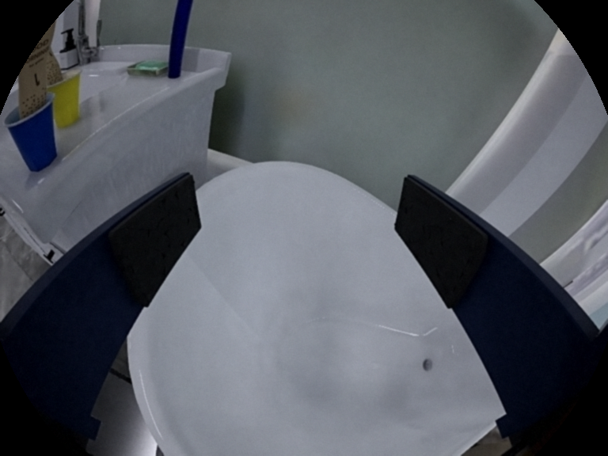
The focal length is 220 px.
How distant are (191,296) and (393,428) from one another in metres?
0.766

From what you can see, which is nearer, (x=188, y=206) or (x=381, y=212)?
(x=188, y=206)

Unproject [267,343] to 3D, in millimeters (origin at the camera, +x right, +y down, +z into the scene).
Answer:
(-114, 363, 634)

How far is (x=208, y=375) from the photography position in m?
0.267

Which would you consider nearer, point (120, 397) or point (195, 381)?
point (195, 381)

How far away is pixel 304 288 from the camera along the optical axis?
74.5 cm

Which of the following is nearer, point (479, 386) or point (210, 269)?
point (210, 269)

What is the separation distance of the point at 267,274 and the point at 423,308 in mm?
756

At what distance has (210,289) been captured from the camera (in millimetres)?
330

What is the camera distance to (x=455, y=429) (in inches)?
14.04

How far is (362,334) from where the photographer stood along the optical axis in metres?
0.843

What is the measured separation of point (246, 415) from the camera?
31.4 cm

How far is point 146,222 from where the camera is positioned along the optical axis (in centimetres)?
5.3

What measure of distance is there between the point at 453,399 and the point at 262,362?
0.863m

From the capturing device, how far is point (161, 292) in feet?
0.695

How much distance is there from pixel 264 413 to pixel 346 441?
0.276 metres

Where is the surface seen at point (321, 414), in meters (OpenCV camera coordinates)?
(0.056, 0.618, 0.558)
